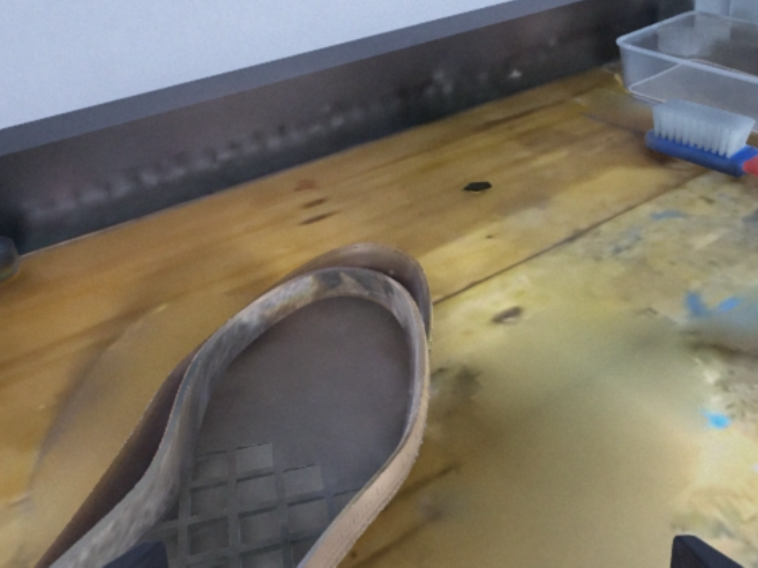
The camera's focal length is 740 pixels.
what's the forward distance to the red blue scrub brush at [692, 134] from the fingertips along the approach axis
39.9 centimeters

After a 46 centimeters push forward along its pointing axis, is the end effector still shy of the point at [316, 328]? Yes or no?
No

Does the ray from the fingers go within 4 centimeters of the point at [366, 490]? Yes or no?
No

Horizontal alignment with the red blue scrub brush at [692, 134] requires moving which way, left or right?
Right

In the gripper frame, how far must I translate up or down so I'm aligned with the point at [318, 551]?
Down 7.1 centimeters

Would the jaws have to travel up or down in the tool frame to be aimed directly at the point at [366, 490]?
Down

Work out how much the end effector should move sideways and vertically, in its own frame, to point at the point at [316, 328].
Left 4.9 centimeters, down 5.5 centimeters

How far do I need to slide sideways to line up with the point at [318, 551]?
Left 3.1 centimeters

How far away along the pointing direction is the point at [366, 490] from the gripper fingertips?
10.9 centimeters

